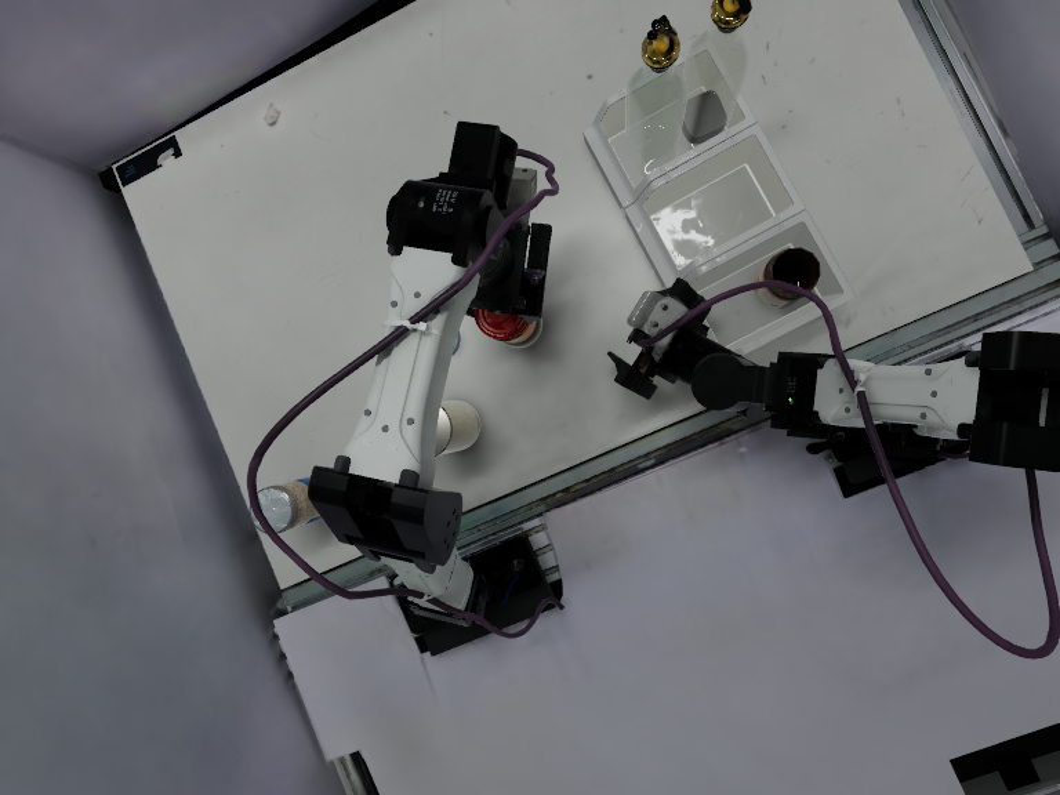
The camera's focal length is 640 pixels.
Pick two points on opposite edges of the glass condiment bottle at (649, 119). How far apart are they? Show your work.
Physical size ≈ 6.9 cm
Endpoints: (625, 119), (683, 119)
Size in the image = 683 − 625 = 58 px
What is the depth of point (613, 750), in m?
0.874
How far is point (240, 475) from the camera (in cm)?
96.5
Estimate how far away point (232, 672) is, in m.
0.847
